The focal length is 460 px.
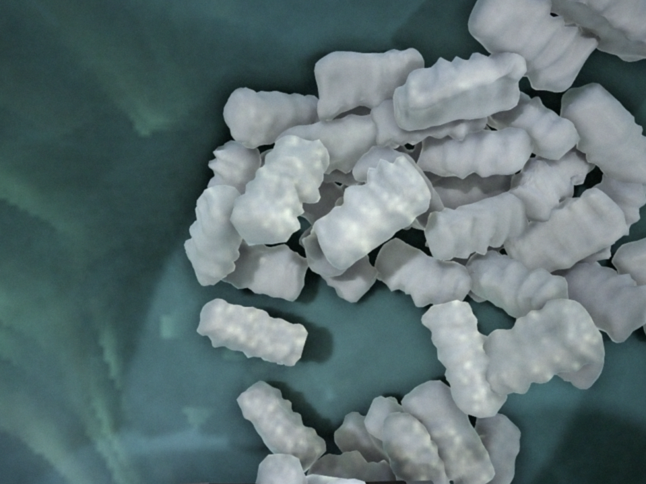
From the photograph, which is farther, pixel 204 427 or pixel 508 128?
pixel 204 427

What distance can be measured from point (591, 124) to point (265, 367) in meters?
0.095

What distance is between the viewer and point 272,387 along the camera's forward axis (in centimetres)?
11.8

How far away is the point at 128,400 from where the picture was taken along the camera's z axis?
11.2 centimetres

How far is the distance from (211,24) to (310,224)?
0.054 m

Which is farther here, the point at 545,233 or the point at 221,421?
the point at 221,421

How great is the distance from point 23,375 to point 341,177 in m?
0.079

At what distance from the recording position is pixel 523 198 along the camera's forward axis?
0.098 meters

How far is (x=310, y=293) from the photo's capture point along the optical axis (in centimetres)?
12.3

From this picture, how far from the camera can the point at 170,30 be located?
83 mm

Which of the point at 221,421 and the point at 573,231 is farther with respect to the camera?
the point at 221,421

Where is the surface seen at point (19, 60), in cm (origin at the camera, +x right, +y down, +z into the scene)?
(-4.5, -2.7, 6.7)

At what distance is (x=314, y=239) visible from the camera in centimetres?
10.1

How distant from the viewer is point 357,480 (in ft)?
0.213

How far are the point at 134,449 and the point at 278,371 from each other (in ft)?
0.127

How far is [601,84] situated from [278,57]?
0.227 ft

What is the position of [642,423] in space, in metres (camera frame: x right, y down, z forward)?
(0.078, 0.044, 0.113)

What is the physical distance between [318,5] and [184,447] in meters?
0.108

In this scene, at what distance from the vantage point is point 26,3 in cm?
6.2

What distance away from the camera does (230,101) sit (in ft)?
0.318

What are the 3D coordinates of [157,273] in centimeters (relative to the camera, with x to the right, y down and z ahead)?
(-4.1, 0.8, 11.5)
